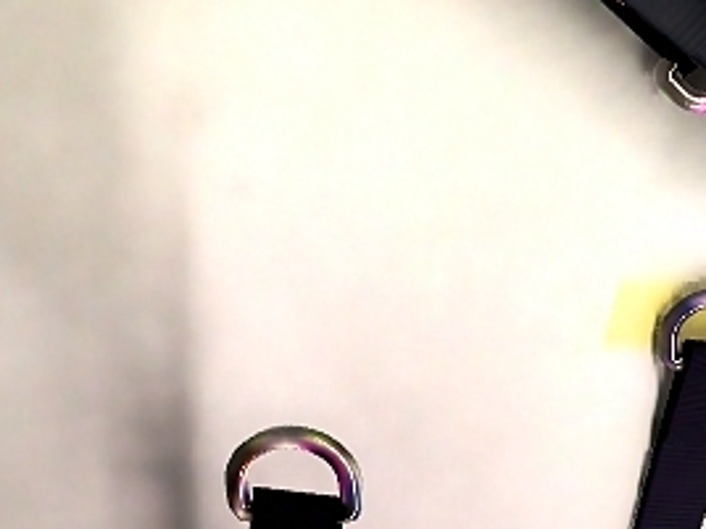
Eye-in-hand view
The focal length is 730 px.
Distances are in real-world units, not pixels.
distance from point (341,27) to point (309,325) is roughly 7 centimeters
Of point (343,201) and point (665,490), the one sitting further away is point (665,490).
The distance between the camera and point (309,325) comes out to 17 centimeters.
